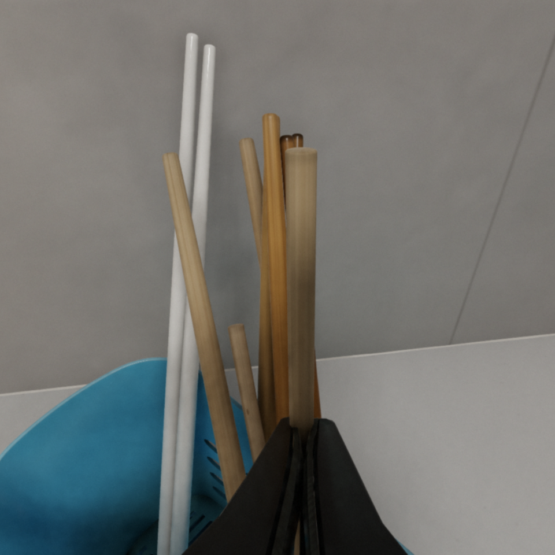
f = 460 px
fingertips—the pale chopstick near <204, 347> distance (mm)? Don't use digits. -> Forty-eight millimetres
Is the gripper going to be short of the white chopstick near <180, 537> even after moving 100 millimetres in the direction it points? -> Nope
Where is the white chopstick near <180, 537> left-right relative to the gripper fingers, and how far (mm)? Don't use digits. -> Left by forty-nine millimetres
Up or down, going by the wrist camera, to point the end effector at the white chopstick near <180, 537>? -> Down
